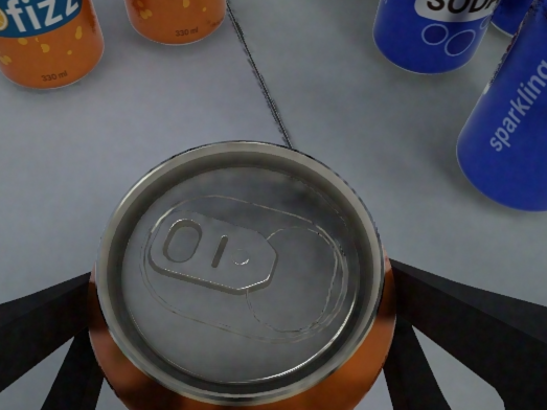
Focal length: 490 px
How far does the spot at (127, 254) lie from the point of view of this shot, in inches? 3.7 in
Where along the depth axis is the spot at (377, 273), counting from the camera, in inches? 3.6 in
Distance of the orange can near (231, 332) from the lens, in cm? 8.7 cm
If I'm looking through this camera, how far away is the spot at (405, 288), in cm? 10.0 cm
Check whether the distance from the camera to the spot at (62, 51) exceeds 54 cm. No
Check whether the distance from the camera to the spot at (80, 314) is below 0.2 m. Yes
